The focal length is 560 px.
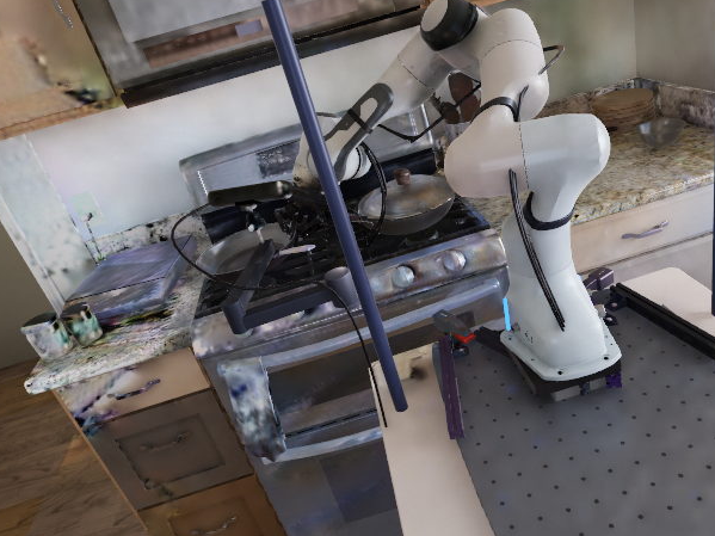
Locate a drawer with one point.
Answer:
(88,399)

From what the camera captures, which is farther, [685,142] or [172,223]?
[172,223]

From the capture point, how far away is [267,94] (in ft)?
5.810

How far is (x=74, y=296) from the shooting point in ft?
5.190

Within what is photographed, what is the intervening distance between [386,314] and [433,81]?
0.528 metres

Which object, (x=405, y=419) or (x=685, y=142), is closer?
(x=405, y=419)

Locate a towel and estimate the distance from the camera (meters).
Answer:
(246, 398), 1.307 meters

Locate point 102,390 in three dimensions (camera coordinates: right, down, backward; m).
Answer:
(-0.615, 0.297, -1.388)

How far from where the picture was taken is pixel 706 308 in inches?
39.93

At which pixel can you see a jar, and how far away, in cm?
(82, 326), 141.0 cm

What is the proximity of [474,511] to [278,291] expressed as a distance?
73.5 cm

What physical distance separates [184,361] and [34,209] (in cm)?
84.3

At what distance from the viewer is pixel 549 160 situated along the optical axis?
82.4cm

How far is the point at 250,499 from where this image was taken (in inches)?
62.85

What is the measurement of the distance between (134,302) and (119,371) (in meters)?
0.199

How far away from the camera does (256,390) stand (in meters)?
1.295

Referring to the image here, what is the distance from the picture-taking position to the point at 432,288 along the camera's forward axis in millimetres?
1316

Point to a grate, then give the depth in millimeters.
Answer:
[475,220], 1404 millimeters

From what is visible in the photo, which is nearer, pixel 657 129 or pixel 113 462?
pixel 113 462

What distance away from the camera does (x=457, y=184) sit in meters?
0.885

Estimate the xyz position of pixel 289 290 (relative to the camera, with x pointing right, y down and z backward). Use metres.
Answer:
(-0.162, 0.055, -1.354)
